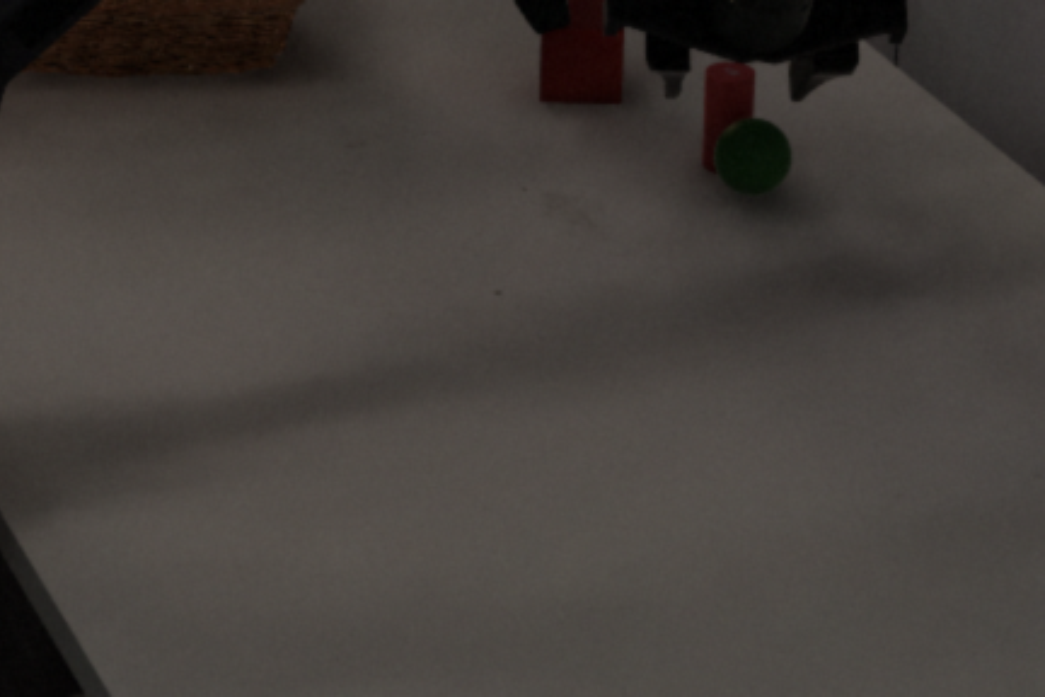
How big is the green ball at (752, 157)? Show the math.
Real span ≈ 4.4 cm
Opposite edges: (752, 119), (752, 196)
Span in the image = 196 − 119 = 77 px
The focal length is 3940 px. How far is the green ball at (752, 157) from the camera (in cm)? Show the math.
Distance = focal length × real span / span in the image = 3940 × 4.4 / 77 = 225.1 cm
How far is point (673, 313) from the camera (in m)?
2.133
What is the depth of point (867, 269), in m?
2.181
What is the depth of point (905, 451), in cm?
200.1
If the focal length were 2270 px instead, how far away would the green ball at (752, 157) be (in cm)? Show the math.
Distance = focal length × real span / span in the image = 2270 × 4.4 / 77 = 129.7 cm
